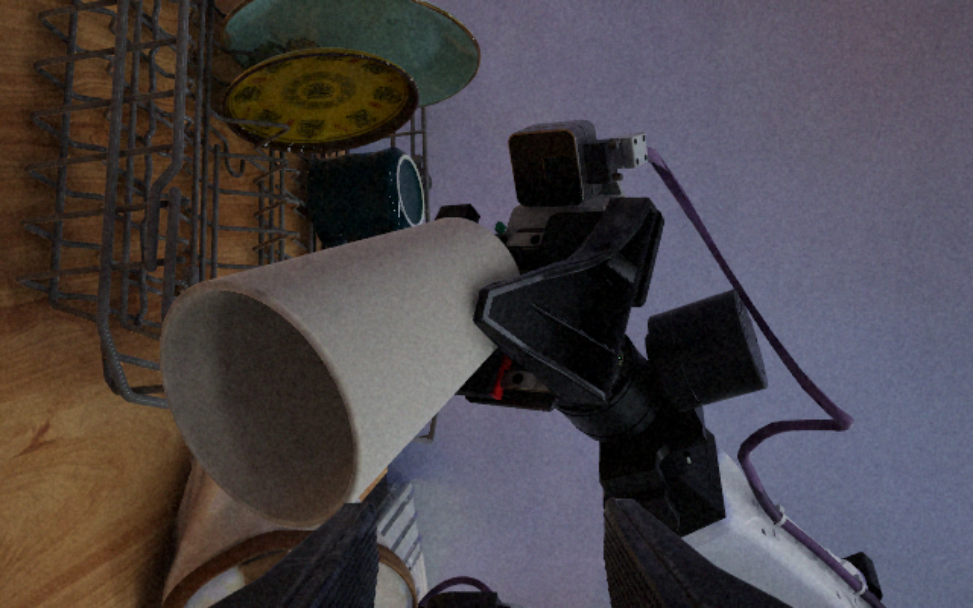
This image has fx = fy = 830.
Operator: Camera view: the grey dish rack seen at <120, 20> left or right of the gripper? Answer in JSON.
Robot: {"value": "left"}
Operator: find the forward offset of the beige cup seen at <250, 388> from the fingertips along the approach axis
Answer in metres. Roughly is fine. Answer in JSON.
Robot: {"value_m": 0.13}
Operator: If the hand keeps moving straight where it points, how far until the fingertips are level with the grey dish rack in metres? Roughly is fine. Answer in JSON.
Robot: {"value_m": 0.33}
Operator: Looking at the image, does the beige cup sit to the right of the end effector? Answer in JSON.
Robot: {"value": false}
Operator: Under 0.66 m from my fingertips to point <95, 579>? Answer in JSON.
Robot: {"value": true}
Operator: Does point <14, 58> lie closer than 0.3 m to the tips of the claw? Answer in JSON.
Robot: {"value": false}
